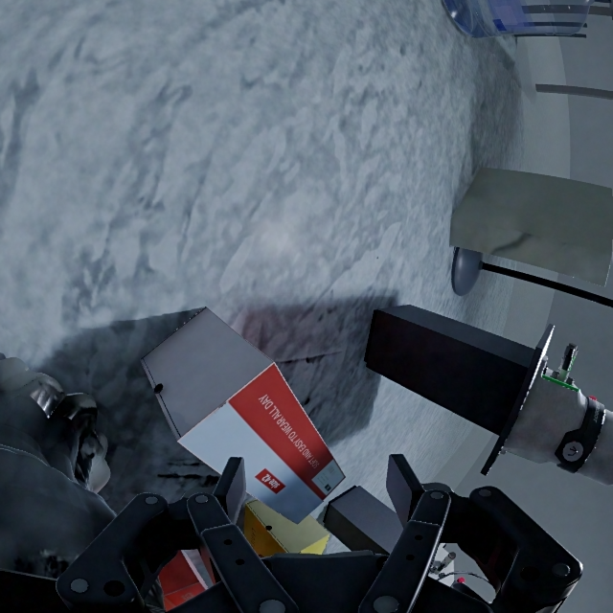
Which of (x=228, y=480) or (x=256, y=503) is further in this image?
(x=256, y=503)

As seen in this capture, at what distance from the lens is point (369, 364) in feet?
2.065

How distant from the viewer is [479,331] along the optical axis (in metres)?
0.533

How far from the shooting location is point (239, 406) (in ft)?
0.831

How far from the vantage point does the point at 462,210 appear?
0.733 meters

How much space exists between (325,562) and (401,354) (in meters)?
0.531

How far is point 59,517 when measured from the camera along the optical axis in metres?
0.115

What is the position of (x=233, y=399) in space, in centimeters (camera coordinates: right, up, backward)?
(-6.3, -8.0, -24.6)

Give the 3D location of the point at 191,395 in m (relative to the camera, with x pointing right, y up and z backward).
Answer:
(-0.107, -0.082, -0.261)

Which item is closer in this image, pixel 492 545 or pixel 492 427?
pixel 492 545

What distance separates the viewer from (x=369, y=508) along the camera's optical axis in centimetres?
75.7

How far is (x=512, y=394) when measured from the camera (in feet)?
1.296

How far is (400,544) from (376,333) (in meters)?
0.557

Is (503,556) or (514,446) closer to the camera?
(503,556)

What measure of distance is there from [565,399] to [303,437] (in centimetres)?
38.9

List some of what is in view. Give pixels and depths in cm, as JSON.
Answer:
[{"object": "grey-green carton", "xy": [548, 229], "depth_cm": 55.1}]

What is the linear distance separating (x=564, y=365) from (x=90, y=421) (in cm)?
67.0

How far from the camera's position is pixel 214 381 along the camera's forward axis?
10.46 inches
